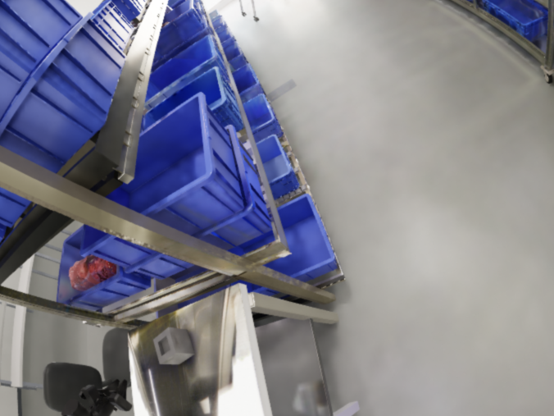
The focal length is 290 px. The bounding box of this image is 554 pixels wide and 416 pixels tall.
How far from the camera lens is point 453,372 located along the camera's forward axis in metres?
0.974

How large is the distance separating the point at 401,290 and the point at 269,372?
720mm

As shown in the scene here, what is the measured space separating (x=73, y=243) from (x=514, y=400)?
7.042ft

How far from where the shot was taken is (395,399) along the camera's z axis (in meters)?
1.056

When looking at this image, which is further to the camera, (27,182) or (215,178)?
(215,178)

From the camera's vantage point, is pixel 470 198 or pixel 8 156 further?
pixel 470 198

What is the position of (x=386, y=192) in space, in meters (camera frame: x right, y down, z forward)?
(0.600, -0.088, 1.513)

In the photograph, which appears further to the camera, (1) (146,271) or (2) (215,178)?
(1) (146,271)

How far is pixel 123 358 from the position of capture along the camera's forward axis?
140.0 cm

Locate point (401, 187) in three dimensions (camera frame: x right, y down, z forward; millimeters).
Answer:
(679, -115, 1473)

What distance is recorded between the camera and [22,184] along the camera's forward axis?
14.61 inches

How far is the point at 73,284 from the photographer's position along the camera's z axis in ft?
3.152

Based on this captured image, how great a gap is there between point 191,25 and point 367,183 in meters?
1.423

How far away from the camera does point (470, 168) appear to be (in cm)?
128.7

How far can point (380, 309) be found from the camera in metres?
1.286

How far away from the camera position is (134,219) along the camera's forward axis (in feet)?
1.822

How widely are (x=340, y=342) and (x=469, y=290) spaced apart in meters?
0.676
